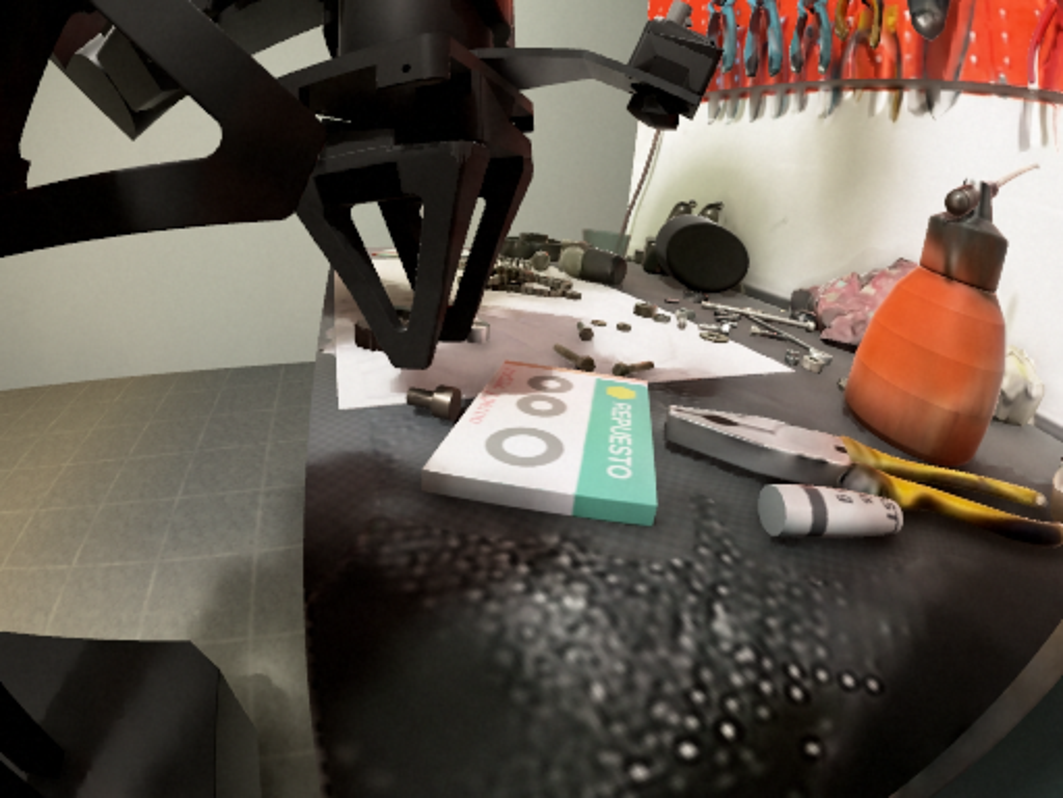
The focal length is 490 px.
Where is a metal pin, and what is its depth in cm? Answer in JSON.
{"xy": [441, 406], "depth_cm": 17.7}
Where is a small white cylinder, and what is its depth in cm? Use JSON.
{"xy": [785, 520], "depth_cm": 12.2}
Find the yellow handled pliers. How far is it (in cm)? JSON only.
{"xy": [742, 447], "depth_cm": 15.9}
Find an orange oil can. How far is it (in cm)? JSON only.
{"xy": [941, 356], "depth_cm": 16.6}
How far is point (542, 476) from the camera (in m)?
0.139
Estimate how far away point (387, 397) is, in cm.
19.8
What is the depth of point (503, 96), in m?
0.145
